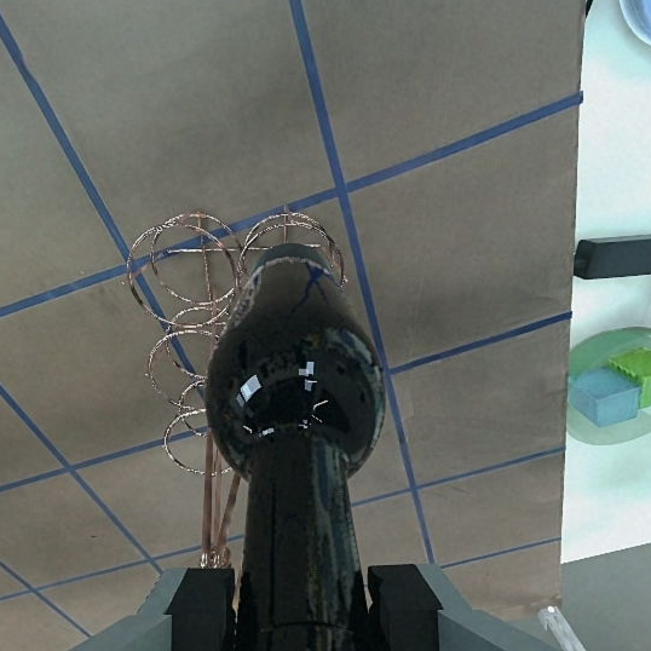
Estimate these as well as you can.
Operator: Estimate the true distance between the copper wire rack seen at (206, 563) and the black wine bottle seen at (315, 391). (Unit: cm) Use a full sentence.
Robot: The straight-line distance between the copper wire rack seen at (206, 563) and the black wine bottle seen at (315, 391) is 7.7 cm.
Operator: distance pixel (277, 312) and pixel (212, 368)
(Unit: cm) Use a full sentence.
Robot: Pixel (277, 312) and pixel (212, 368) sit about 3.1 cm from each other.
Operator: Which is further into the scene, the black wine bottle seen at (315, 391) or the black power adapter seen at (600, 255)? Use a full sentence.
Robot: Of the black wine bottle seen at (315, 391) and the black power adapter seen at (600, 255), the more remote from the camera is the black power adapter.
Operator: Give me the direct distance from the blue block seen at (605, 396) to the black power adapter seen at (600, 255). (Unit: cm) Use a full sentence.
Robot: Going straight from the blue block seen at (605, 396) to the black power adapter seen at (600, 255) covers 21.5 cm.
